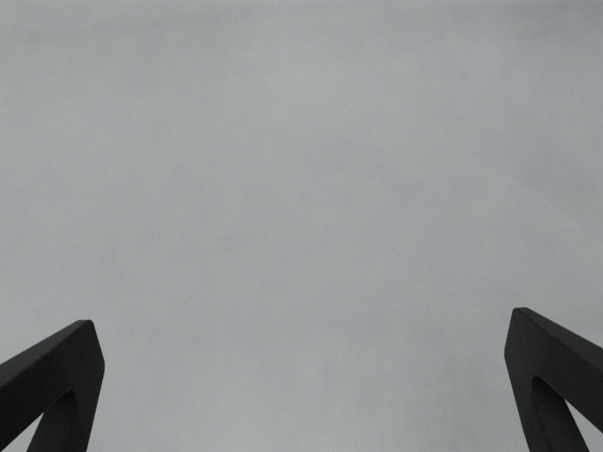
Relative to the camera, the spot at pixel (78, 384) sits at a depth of 10.9 centimeters.
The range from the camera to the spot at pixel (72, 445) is 10.6 centimeters.
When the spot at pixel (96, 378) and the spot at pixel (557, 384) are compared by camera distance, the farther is the spot at pixel (96, 378).
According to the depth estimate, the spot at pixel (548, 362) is 9.8 centimeters from the camera.
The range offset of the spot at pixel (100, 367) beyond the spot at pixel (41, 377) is 2.5 centimeters.
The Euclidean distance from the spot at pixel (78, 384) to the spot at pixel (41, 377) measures 1.5 centimeters.
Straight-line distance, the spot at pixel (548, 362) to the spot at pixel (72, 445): 9.1 centimeters.
